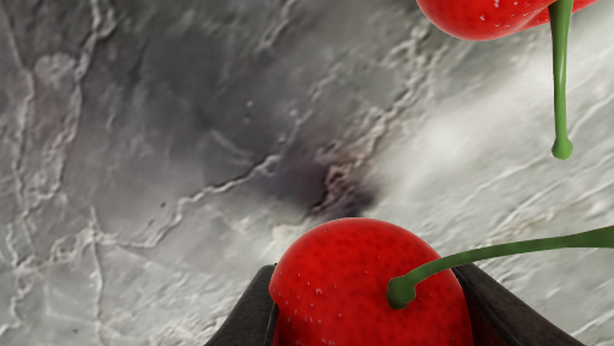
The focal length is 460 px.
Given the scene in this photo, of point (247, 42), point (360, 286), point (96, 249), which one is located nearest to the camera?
point (360, 286)

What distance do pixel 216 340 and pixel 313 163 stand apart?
6.1cm

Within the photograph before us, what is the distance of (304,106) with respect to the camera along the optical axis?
0.369 feet

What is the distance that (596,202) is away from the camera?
4.79 inches

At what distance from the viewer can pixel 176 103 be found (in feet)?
0.371

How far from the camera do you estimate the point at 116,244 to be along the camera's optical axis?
0.435 ft

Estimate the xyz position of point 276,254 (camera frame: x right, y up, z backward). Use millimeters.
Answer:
(-9, -23, -132)

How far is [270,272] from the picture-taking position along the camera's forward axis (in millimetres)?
96

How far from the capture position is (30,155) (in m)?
0.121

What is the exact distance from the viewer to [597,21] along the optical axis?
0.333 ft

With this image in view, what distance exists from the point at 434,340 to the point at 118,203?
9.1 centimetres

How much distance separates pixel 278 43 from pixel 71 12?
0.047 m

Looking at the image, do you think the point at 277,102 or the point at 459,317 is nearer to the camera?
the point at 459,317

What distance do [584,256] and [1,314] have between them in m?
0.177

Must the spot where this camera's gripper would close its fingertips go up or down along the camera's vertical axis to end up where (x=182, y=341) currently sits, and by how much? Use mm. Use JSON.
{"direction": "down", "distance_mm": 28}

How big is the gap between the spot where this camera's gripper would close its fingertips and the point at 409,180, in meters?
0.035

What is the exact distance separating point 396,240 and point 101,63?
0.261 ft

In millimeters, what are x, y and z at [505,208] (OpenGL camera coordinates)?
(53, -9, -123)

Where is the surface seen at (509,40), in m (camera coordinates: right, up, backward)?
(0.046, 0.030, -0.104)

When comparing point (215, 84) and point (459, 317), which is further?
point (215, 84)

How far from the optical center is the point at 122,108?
4.49 inches

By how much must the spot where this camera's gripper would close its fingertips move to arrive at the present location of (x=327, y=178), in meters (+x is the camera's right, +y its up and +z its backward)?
(-0.006, 0.025, -0.019)

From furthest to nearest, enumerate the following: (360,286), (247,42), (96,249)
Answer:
1. (96,249)
2. (247,42)
3. (360,286)

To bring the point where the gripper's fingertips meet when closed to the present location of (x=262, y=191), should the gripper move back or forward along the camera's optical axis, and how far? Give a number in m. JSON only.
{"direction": "forward", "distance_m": 0.021}

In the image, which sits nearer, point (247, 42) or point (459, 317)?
point (459, 317)

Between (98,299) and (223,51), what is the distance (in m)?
0.088

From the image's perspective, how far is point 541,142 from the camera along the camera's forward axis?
4.52 inches
